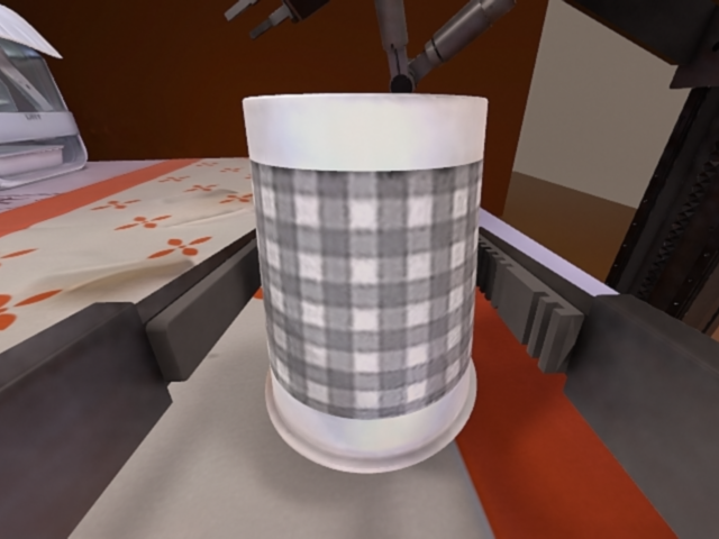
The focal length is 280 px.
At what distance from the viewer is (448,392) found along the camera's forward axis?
0.075 m

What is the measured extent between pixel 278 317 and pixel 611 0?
0.523 metres

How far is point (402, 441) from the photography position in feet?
0.244

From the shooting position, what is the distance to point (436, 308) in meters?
0.061

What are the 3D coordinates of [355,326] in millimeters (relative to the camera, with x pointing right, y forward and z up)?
(0, 60, -12)

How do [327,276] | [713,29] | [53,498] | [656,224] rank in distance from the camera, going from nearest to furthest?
[53,498] → [327,276] → [713,29] → [656,224]

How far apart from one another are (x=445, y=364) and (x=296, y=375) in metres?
0.037

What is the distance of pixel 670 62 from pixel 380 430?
0.581 metres

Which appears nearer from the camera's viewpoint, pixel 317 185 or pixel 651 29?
pixel 317 185

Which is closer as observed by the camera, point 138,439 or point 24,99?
point 138,439

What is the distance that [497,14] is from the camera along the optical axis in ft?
1.894

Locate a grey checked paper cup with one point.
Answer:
[328, 175]

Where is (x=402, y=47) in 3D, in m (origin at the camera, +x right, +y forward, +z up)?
(0.105, 0.655, 0.517)

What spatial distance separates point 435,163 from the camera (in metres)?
0.049

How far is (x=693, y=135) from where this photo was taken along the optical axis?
1.220 feet

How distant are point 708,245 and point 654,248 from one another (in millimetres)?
115

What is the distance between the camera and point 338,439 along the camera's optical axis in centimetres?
7.5

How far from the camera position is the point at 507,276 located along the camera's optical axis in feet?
0.197
